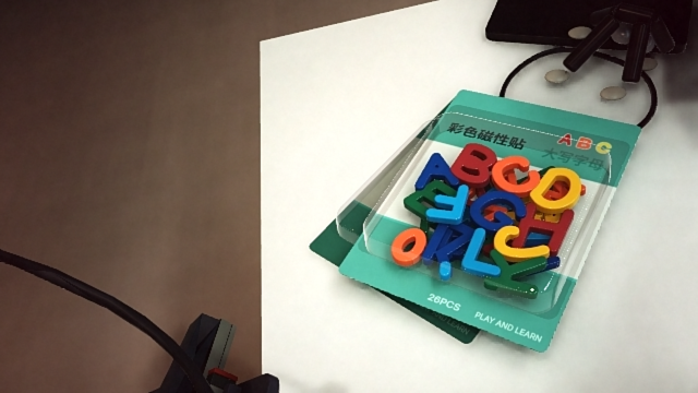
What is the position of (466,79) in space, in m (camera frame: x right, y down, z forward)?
(0.099, -0.099, 0.542)

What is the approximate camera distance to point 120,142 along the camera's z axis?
181.5 centimetres

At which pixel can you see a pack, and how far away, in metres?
(471, 178), 0.409 metres

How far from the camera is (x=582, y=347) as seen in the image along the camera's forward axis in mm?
365

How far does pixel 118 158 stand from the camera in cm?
176.7

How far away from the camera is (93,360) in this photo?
133.5 cm

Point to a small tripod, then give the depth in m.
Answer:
[637,24], 0.476 m

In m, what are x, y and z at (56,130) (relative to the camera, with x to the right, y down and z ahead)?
(-0.877, -0.198, 1.916)

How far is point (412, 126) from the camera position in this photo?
1.694 ft

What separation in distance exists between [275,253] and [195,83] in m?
1.584

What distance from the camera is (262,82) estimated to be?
59.6cm

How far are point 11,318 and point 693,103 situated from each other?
146.1 cm

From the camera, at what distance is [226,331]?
0.227m

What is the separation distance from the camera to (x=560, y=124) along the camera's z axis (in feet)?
1.486

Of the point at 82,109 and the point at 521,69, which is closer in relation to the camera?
the point at 521,69

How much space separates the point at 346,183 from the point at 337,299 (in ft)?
0.339

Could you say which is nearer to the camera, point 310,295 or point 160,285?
point 310,295

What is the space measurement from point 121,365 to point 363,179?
1.020m

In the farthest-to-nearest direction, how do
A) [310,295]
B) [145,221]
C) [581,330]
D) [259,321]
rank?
[145,221] → [259,321] → [310,295] → [581,330]
